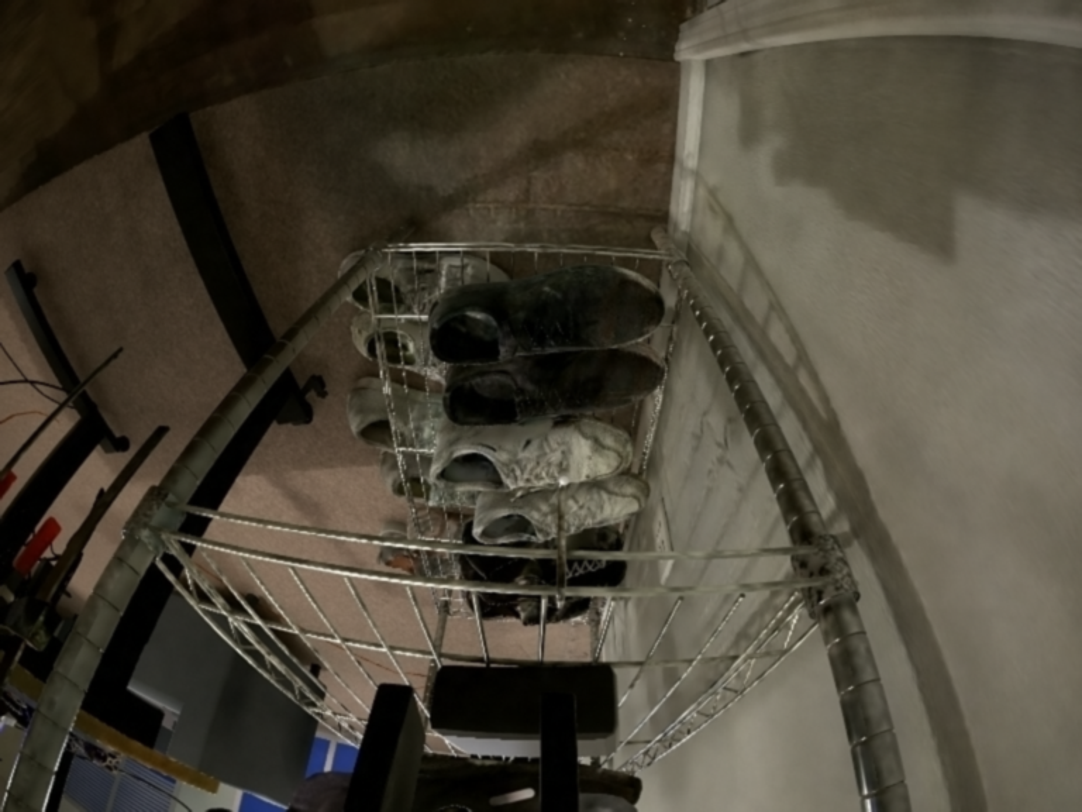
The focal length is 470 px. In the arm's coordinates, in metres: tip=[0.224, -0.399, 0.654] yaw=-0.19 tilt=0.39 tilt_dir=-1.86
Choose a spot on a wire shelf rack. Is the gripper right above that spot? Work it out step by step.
Wire shelf rack: at (812, 551)
Going straight down, the gripper lands at: (548, 179)
Gap right in the image ≈ 0.147 m
Gap up in the image ≈ -0.064 m
Image right, in the arm's axes = (cos(yaw), sin(yaw)) = (cos(-0.19), sin(-0.19)) = (0.982, -0.189)
Image up, in the arm's axes = (-sin(yaw), cos(yaw)) = (0.189, 0.982)
Move = gap right × image right + gap up × image up = 0.147 × (0.982, -0.189) + (-0.064) × (0.189, 0.982) = (0.132, -0.091) m
New position = tip + move = (0.224, -0.399) + (0.132, -0.091) = (0.356, -0.490) m
Length of the move = √(0.132² + (-0.091)²) = 0.160 m
Lined up (within 0.02 m)? 0.160 ≥ 0.02, so no
